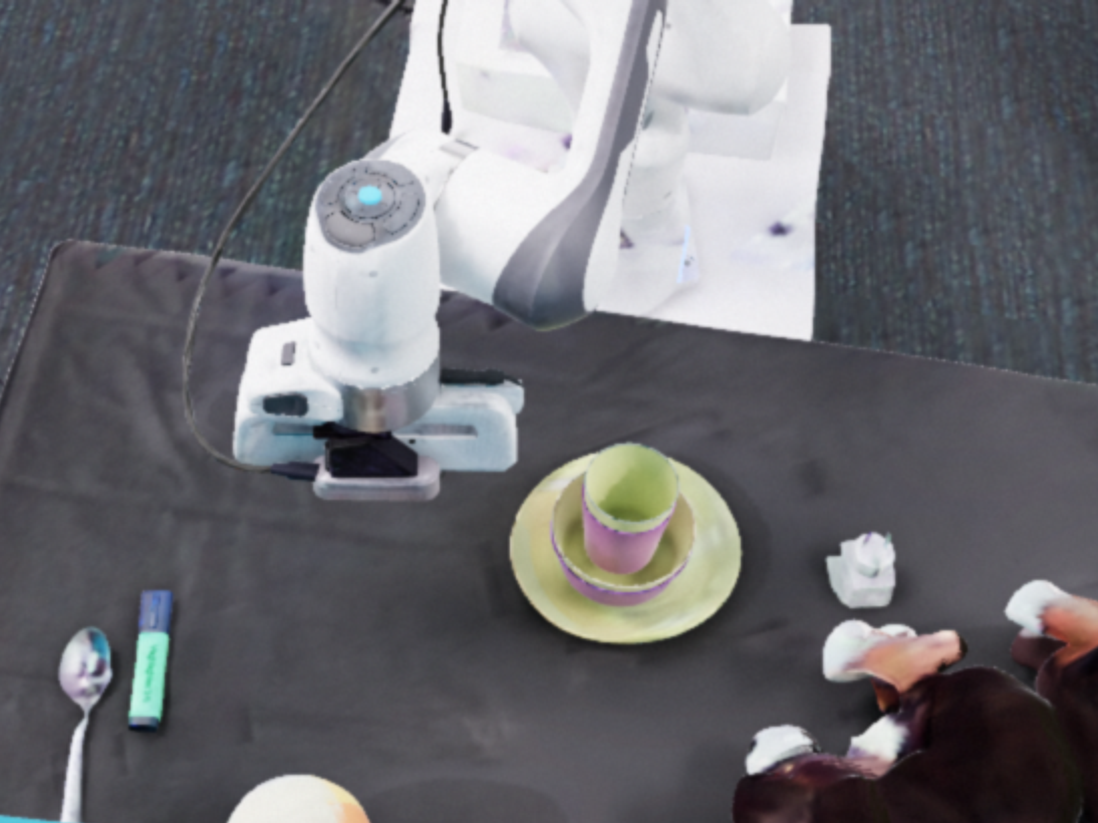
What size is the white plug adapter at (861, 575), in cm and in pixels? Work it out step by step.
Real span ≈ 5.9 cm
Opposite edges: (859, 536), (863, 605)
Apparent span = √((863 − 859)² + (605 − 536)²) = 69 px
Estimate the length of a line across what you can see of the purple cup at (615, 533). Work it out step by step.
Real span ≈ 6.2 cm
Opposite edges: (584, 525), (657, 545)
Apparent span = √((657 − 584)² + (545 − 525)²) = 76 px
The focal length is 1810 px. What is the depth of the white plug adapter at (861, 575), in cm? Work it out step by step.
Distance from the camera = focal length × real span ÷ apparent span = 1810 × 5.9 ÷ 69 = 154.8 cm
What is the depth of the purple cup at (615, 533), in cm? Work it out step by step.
Distance from the camera = focal length × real span ÷ apparent span = 1810 × 6.2 ÷ 76 = 147.7 cm
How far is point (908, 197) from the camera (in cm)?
258.6
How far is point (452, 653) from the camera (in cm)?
145.9
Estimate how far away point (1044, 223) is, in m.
2.586
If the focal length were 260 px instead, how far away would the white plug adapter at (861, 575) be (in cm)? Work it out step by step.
Distance from the camera = focal length × real span ÷ apparent span = 260 × 5.9 ÷ 69 = 22.2 cm
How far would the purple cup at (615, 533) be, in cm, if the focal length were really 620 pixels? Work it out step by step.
Distance from the camera = focal length × real span ÷ apparent span = 620 × 6.2 ÷ 76 = 50.6 cm
